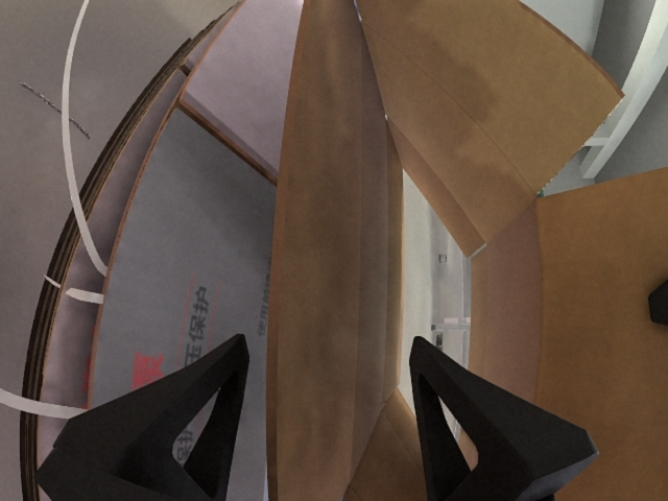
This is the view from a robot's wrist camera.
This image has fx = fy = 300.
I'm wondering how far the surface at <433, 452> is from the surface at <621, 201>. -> Close to 16.2 centimeters.
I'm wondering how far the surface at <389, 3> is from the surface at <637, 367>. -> Close to 28.0 centimeters.
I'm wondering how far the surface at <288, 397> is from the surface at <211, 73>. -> Close to 16.3 centimeters.
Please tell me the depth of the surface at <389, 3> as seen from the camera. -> That's 16.3 centimeters.
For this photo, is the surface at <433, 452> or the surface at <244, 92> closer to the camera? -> The surface at <433, 452>.
